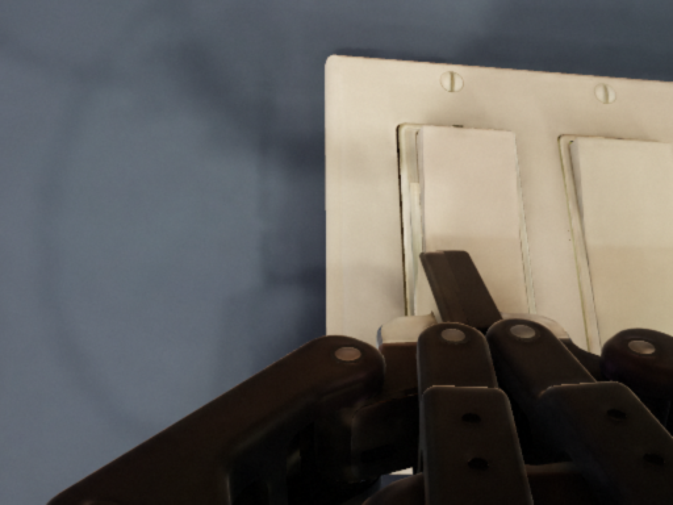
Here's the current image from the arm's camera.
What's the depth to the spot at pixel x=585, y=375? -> Relative to the camera, the spot at pixel x=585, y=375 sits at a depth of 11.3 cm.
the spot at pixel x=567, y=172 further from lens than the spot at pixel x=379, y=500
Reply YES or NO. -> YES
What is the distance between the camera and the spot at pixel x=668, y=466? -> Measured from the camera, the spot at pixel x=668, y=466 is 8.7 cm away.
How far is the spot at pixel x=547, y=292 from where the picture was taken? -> Looking through the camera, the spot at pixel x=547, y=292 is about 18.7 cm away.
